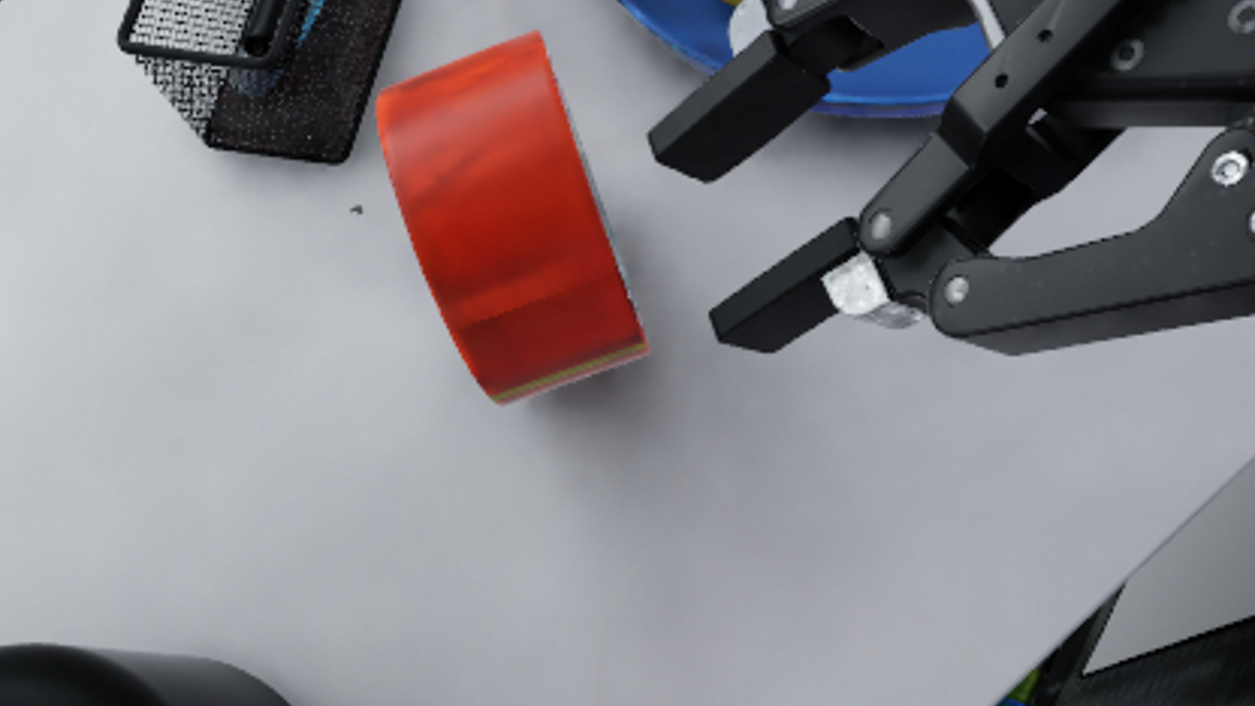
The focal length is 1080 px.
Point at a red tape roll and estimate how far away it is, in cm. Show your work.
Position in the image: (523, 221)
Edges: (450, 63), (564, 382)
Size in the image = sqrt((564 - 450)^2 + (382 - 63)^2) = 339 px
Real size ≈ 9.2 cm
Depth = focal length * real size / size in the image = 1080 * 9.2 / 339 = 29.3 cm
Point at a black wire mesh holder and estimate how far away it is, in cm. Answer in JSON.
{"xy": [128, 22], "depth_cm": 35.7}
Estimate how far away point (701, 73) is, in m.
0.39
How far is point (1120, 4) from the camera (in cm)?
16.7
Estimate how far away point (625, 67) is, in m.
0.39
